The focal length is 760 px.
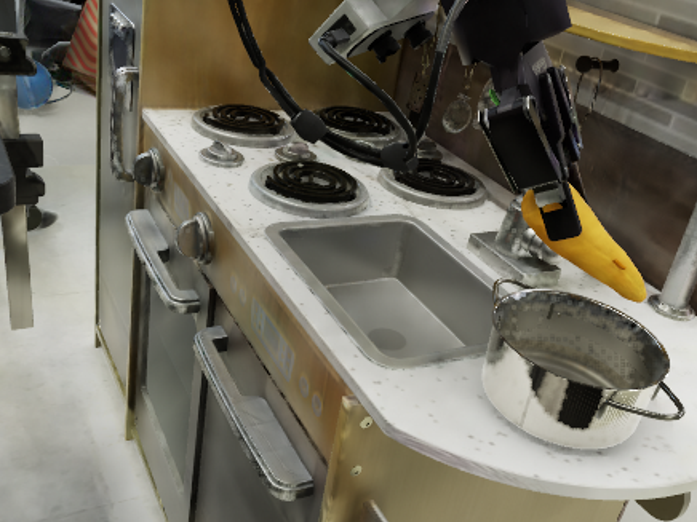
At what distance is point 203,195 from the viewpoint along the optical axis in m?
0.826

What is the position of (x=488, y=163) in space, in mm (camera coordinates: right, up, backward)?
(184, 128, -998)

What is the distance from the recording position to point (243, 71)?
3.454 feet

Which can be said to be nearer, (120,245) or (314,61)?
(314,61)

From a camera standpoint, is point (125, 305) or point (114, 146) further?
point (125, 305)

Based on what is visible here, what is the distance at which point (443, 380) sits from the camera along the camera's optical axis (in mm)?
577

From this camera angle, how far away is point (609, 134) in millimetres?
815

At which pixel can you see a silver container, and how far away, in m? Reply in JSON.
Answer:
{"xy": [568, 385], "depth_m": 0.497}

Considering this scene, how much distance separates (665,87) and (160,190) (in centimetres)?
60.1

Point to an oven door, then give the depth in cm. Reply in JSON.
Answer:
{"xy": [162, 367], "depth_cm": 109.5}

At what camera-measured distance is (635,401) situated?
0.506m

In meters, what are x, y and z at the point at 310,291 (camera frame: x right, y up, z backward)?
(-0.032, -0.026, -0.663)

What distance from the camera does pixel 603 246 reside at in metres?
0.500

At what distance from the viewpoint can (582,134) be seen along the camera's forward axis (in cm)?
84.9

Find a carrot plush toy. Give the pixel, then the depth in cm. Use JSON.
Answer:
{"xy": [597, 245], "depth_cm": 49.9}

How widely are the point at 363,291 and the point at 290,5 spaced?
45.1 centimetres

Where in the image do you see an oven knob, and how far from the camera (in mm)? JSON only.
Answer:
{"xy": [186, 232], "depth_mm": 819}

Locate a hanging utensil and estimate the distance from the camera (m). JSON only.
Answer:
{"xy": [461, 118], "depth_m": 0.953}

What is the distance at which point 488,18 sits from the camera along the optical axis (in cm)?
45.0

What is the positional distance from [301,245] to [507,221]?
207mm

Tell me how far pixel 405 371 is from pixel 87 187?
172.0 cm

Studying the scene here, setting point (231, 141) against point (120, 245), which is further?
point (120, 245)
